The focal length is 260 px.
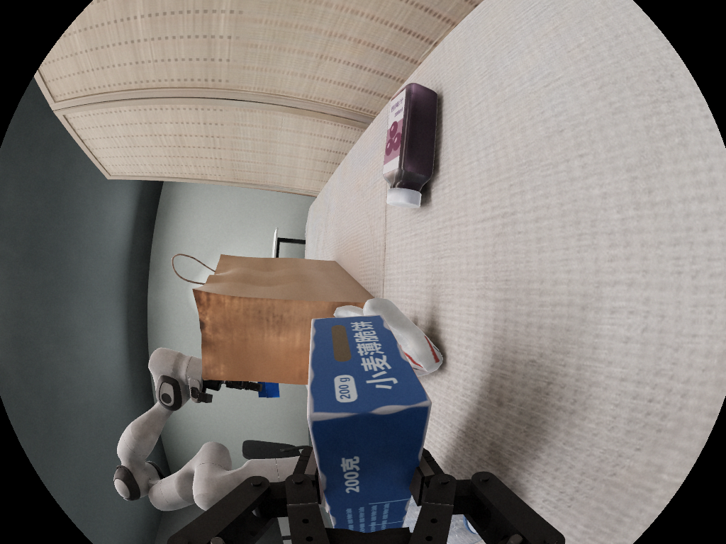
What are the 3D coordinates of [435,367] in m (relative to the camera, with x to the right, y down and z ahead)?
(0.074, 0.097, 0.251)

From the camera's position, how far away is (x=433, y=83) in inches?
11.38

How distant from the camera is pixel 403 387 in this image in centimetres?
10.2

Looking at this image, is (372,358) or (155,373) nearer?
(372,358)

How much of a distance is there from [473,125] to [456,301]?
0.601 ft

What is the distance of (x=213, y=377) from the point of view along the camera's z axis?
34.5 centimetres

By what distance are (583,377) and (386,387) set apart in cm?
13.7

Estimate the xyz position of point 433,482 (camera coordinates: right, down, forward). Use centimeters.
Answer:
(3.1, 9.3, 8.8)

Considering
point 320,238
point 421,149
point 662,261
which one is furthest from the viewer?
point 320,238

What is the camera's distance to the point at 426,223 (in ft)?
1.01

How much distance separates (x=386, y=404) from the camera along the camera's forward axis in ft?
0.30

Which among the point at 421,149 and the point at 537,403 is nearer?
the point at 537,403

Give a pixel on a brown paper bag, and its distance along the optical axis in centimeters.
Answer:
[281,302], 35.0 centimeters

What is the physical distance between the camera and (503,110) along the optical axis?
18.8 cm

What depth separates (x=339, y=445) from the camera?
0.298 ft

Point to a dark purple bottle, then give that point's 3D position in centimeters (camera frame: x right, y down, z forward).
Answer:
(403, 151), at (4.5, -13.6, 27.6)

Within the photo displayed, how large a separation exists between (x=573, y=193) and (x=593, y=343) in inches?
3.99

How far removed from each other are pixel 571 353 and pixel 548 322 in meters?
0.03

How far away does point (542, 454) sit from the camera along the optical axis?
0.429 feet
